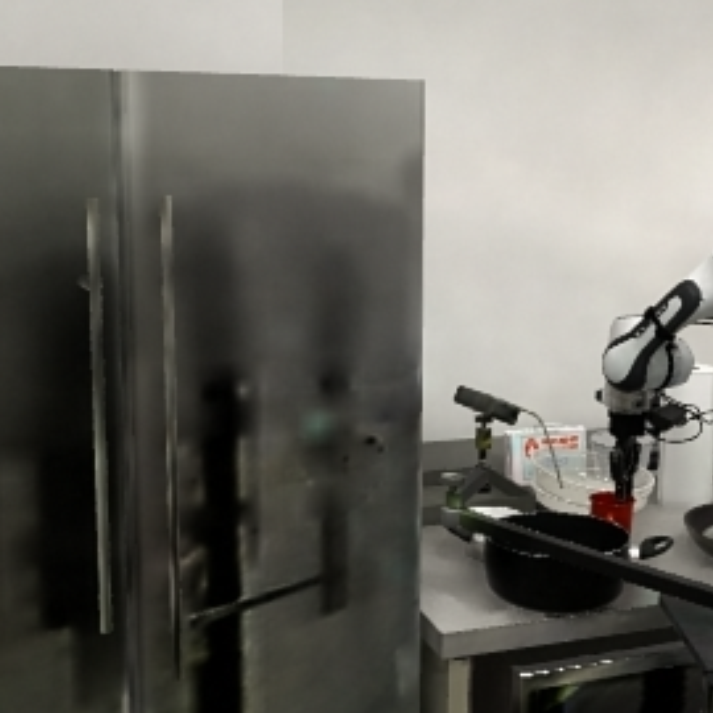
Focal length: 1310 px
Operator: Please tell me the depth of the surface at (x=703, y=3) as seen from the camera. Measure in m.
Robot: 2.88 m
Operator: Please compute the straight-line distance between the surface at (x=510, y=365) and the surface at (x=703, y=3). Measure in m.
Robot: 0.93 m
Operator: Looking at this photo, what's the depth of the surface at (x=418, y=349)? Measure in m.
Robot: 1.96 m
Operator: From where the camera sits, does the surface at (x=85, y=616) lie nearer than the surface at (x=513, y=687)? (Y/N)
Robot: Y
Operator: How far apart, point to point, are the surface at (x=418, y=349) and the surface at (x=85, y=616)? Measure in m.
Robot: 0.60 m
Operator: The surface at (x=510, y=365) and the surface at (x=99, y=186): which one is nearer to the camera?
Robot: the surface at (x=99, y=186)
